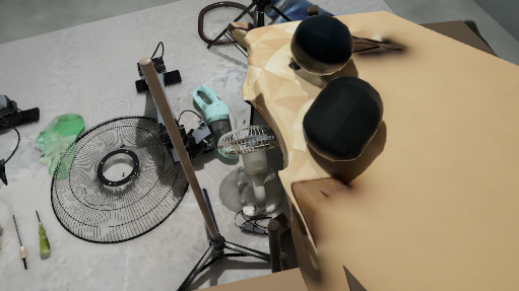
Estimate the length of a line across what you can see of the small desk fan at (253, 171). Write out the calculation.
Actual size ~ 30.3 cm
Opposite edges: (243, 127), (264, 213)
Size in the image = sqrt((264 - 243)**2 + (213 - 127)**2) = 89 px
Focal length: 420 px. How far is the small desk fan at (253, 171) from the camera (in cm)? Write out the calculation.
Depth = focal length * actual size / size in the image = 420 * 30.3 / 89 = 143.0 cm
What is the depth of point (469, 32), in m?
1.353
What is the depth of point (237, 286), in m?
0.722
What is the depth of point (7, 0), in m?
2.361
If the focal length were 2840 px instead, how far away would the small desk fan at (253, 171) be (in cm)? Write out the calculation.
Depth = focal length * actual size / size in the image = 2840 * 30.3 / 89 = 966.9 cm
